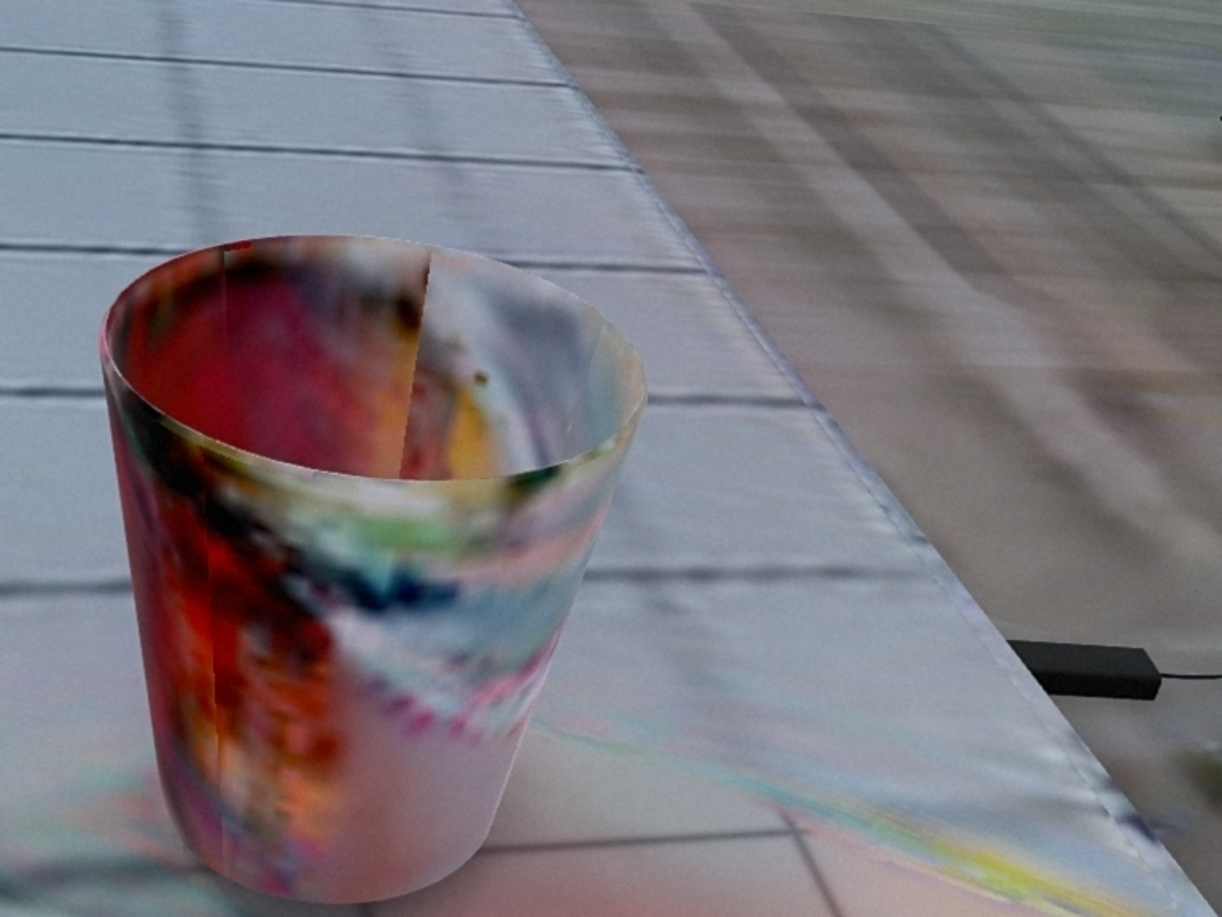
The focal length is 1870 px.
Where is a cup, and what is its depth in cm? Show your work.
Position in the image: (455, 405)
Opposite edges: (355, 235), (444, 877)
Span in the image = sqrt((444 - 355)^2 + (877 - 235)^2) = 648 px
True span ≈ 9.2 cm
Depth = focal length * true span / span in the image = 1870 * 9.2 / 648 = 26.5 cm
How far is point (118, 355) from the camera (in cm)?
24.1
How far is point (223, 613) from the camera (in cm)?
22.8
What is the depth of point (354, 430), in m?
0.282
